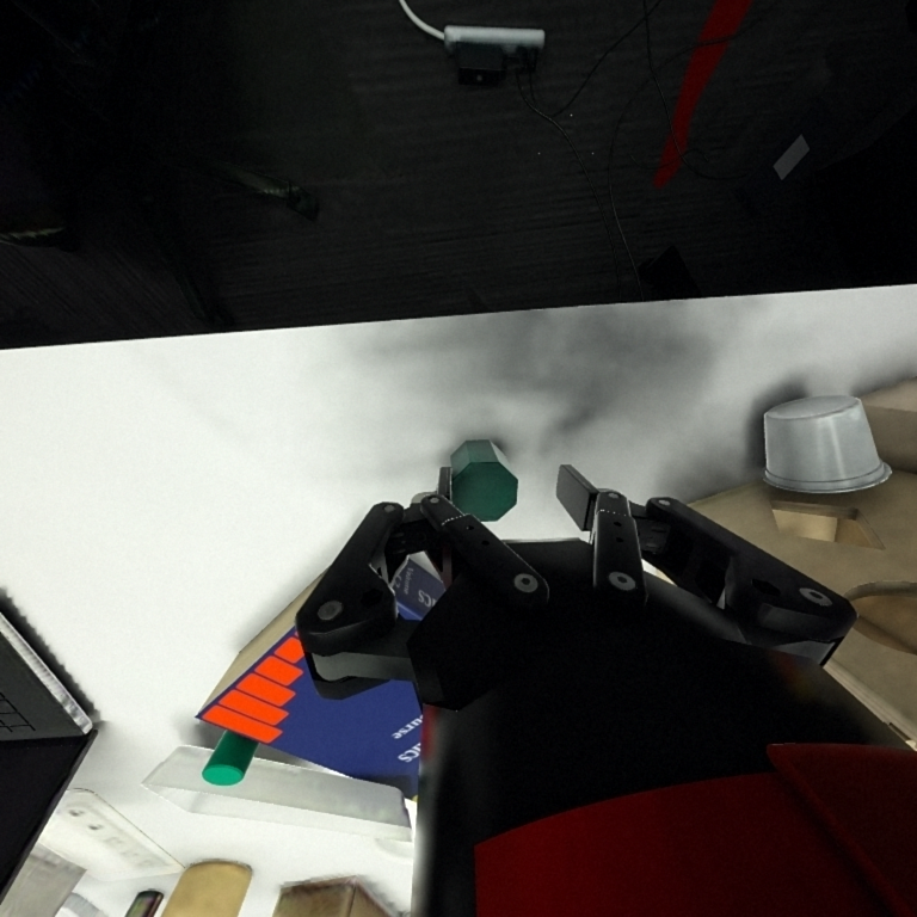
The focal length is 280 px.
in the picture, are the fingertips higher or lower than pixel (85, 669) Higher.
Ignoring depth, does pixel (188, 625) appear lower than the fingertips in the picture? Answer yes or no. Yes.
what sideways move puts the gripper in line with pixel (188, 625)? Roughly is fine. Left 25 cm.
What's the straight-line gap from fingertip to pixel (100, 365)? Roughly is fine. 24 cm.
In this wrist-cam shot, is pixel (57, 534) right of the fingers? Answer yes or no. No.
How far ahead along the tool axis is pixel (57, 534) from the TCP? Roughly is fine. 1 cm.
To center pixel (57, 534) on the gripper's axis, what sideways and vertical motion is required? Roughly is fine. Left 31 cm; down 5 cm.
